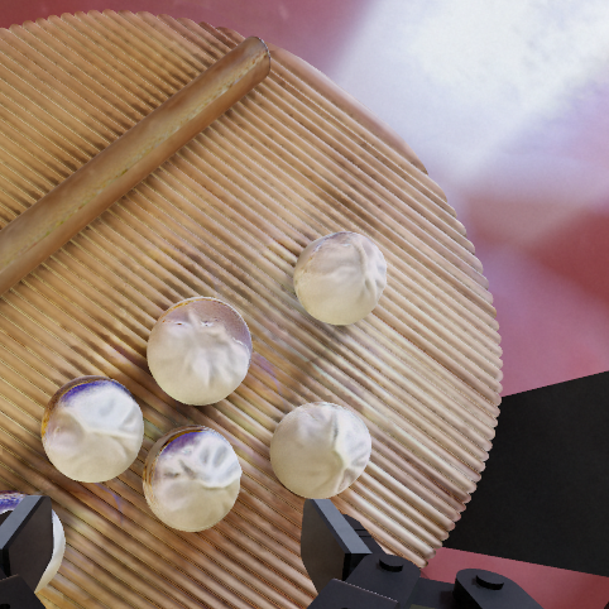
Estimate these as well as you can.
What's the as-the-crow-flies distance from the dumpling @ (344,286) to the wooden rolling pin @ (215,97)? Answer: 6.3 inches
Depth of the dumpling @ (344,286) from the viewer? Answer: 12.8 inches
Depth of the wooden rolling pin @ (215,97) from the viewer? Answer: 14.3 inches
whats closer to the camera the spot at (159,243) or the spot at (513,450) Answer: The spot at (159,243)
